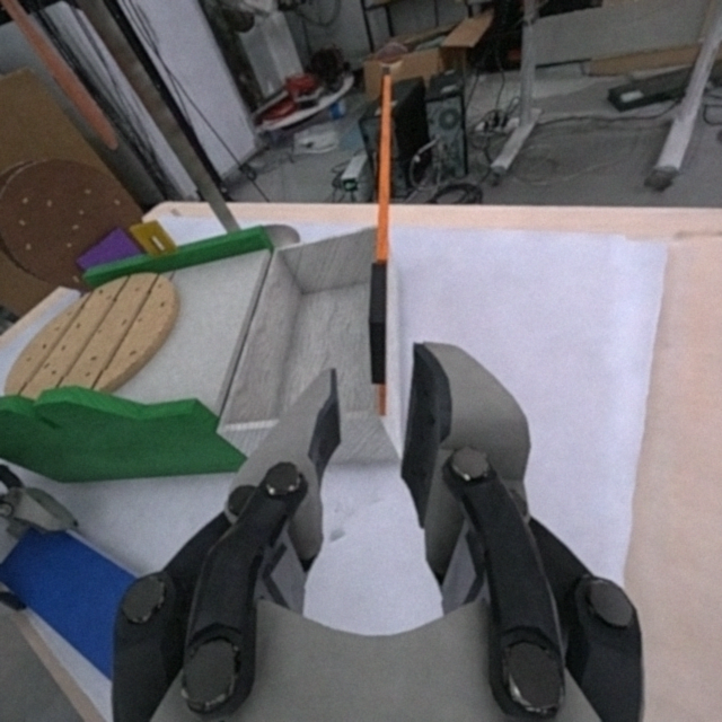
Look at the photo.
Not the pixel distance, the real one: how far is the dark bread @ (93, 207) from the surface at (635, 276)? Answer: 65.7 cm or so.
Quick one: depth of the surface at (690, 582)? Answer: Somewhere near 21.0 cm.
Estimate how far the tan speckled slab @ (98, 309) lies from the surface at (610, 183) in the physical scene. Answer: Roughly 168.0 cm.
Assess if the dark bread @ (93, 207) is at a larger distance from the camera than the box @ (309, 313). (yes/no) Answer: yes
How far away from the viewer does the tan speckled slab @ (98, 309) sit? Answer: I'd estimate 37.3 cm.
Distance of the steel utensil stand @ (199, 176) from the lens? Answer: 43.0 cm or so.
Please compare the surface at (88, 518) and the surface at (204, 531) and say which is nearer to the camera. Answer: The surface at (204, 531).
